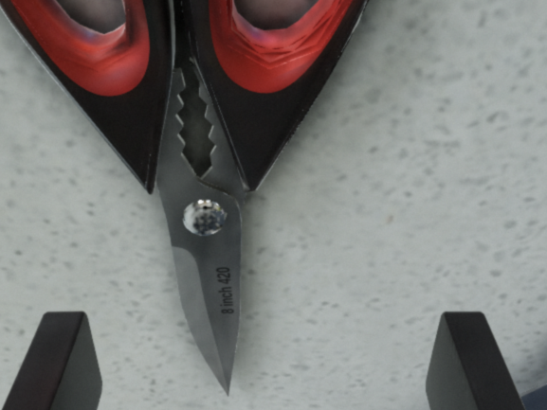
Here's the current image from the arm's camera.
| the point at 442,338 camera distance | 4.2 in |
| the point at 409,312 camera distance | 8.9 in |
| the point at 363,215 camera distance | 7.6 in |
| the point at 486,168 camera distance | 7.2 in |
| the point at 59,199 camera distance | 7.3 in |
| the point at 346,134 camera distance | 6.8 in |
